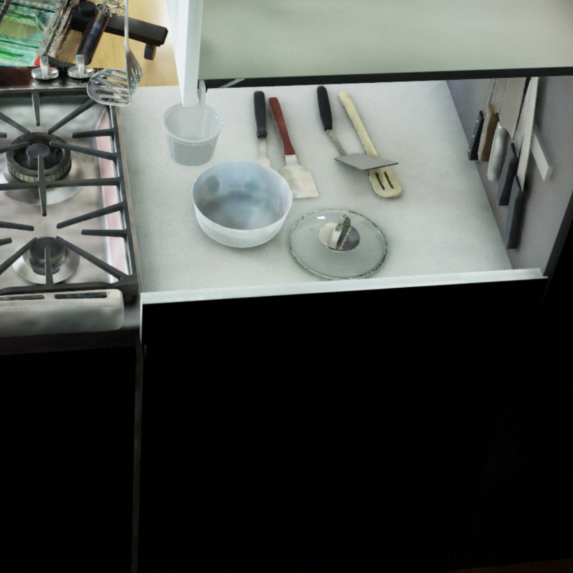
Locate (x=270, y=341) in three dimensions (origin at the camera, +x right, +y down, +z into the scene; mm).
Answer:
(-27, 93, 2276)

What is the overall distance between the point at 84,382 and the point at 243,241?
1.190ft

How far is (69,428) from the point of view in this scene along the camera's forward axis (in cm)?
239.7

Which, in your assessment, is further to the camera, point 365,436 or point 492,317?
point 365,436

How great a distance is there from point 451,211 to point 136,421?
2.284 ft

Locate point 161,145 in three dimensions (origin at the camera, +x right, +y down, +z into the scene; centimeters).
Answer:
(-23.5, -26.5, 254.7)

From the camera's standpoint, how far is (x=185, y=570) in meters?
2.786

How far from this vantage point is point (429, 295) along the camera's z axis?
88.52 inches

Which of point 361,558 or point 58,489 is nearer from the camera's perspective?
point 58,489

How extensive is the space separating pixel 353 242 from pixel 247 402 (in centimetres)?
33.7

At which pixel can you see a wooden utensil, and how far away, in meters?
[377,187], 2.514 meters

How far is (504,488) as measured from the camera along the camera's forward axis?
9.209 ft

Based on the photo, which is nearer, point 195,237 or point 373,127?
point 195,237

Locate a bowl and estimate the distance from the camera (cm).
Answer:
(263, 200), 246.5 cm

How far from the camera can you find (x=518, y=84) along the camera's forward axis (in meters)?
2.302

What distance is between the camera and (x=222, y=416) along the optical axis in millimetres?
2410

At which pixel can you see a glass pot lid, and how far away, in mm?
(349, 239), 2388 mm

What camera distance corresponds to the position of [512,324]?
235.3 cm

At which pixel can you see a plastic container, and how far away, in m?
(188, 123), 2.554 m

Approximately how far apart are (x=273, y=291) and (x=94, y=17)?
3.619ft

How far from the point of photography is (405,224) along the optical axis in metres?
2.467

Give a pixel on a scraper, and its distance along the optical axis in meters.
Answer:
[293,174], 2.523 meters

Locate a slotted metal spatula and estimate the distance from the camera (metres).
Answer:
(99, 76), 2.038 metres
